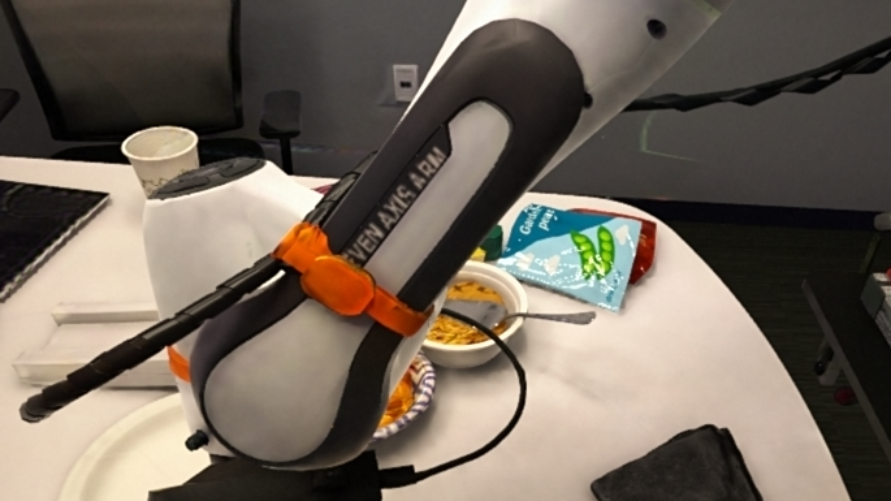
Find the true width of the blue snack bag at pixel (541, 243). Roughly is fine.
Roughly 17 cm.
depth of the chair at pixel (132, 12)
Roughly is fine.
Roughly 164 cm.
